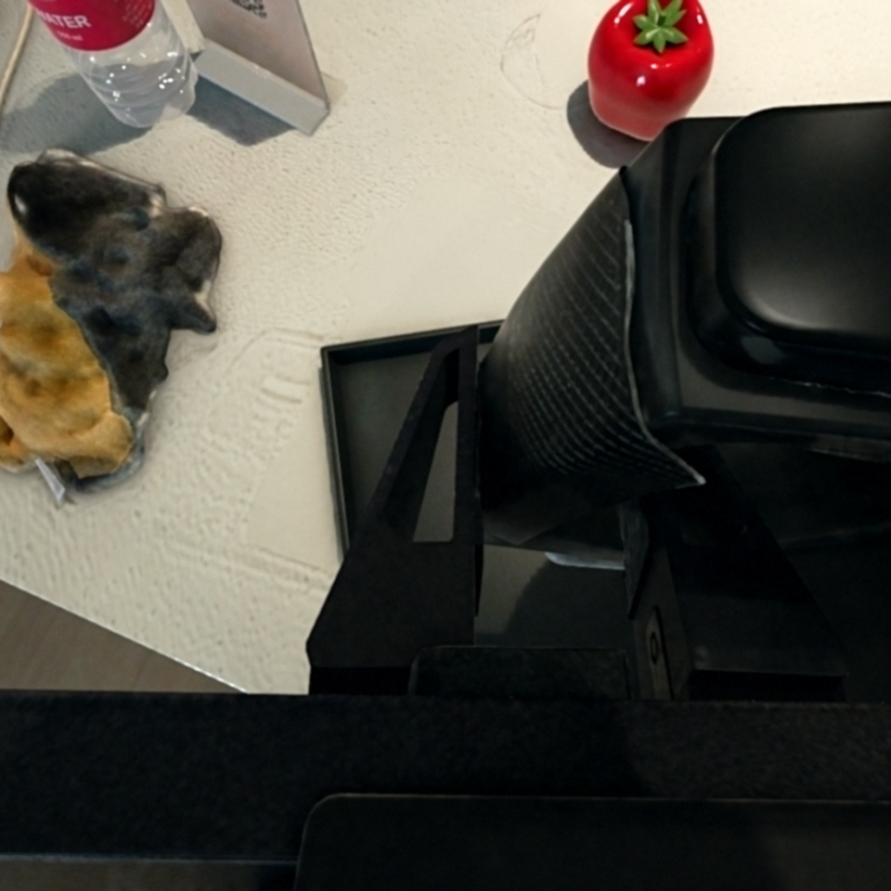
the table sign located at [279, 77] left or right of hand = Left
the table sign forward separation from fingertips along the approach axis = 368 mm
